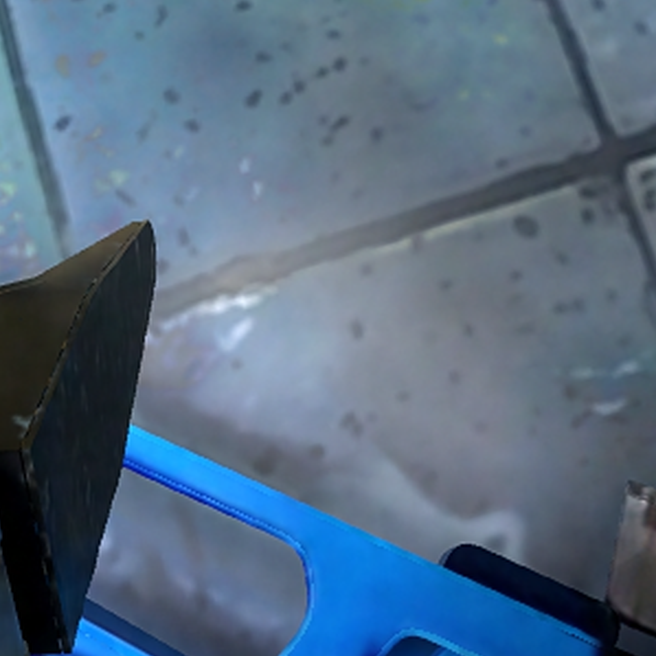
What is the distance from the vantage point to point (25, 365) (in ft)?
0.282

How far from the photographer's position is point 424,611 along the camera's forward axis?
0.717 ft

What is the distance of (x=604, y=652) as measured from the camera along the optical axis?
8.49 inches

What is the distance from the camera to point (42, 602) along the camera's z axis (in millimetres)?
82

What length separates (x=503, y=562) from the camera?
23.2 centimetres

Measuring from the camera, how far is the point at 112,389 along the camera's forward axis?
10.5 centimetres

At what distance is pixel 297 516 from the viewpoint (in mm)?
224

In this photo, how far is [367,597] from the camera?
220 mm

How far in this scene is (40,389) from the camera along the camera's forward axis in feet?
0.271
